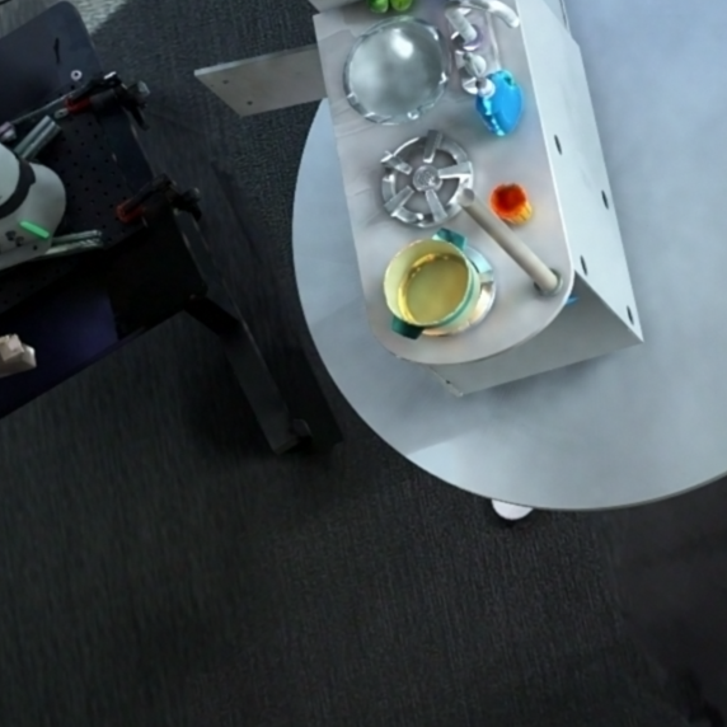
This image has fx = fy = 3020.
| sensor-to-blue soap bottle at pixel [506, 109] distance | 420 centimeters |
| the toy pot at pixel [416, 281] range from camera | 421 centimeters |
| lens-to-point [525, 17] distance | 435 centimeters |
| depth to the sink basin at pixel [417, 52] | 440 centimeters |
